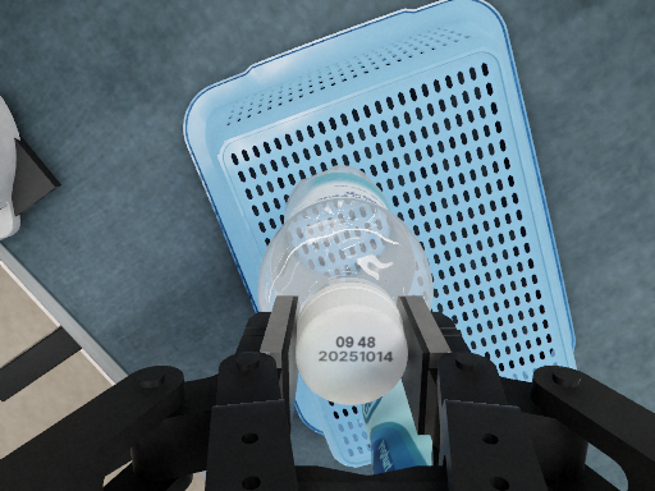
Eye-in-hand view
Operator: What's the camera's distance to the blue basket at (480, 19)? (Unit: cm) Just the number.
Robot: 37.2
Operator: Let me know the depth of pixel (114, 348). (Unit: cm) Just the number.
Robot: 45.9
Operator: depth of pixel (619, 427)
(Unit: cm) Just the number.
Robot: 8.3
